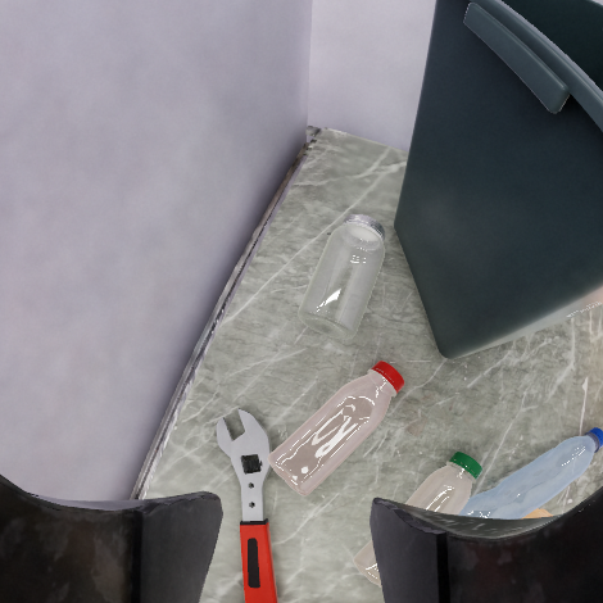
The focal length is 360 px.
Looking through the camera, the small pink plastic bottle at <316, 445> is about 323 mm away.
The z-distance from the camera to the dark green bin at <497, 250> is 235 mm.
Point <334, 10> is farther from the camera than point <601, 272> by 222 mm.
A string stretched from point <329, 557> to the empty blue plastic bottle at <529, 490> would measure 230 mm.
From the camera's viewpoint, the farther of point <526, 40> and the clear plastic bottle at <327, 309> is the clear plastic bottle at <327, 309>.
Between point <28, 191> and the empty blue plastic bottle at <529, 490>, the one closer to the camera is point <28, 191>.
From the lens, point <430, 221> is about 344 mm away.
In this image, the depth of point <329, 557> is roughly 325 mm.
